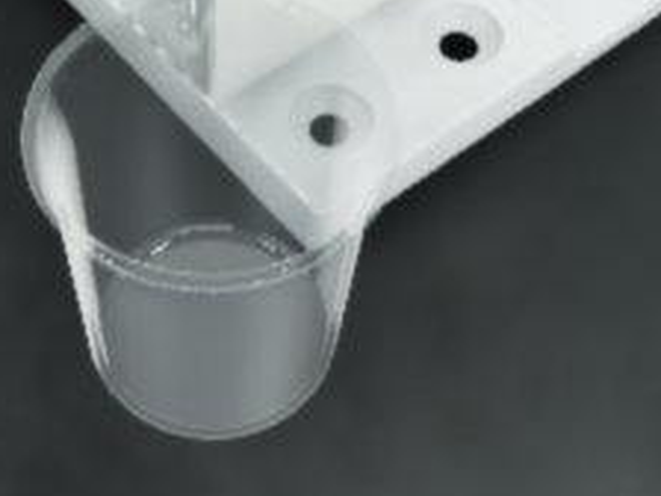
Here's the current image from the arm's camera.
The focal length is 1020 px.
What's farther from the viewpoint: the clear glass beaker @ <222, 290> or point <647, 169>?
point <647, 169>
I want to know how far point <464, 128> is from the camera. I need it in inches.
7.8
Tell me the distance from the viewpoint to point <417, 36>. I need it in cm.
20.6
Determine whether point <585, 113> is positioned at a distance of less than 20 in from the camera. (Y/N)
Y
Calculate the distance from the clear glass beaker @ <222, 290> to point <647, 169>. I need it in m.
0.117
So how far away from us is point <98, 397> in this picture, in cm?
17.2
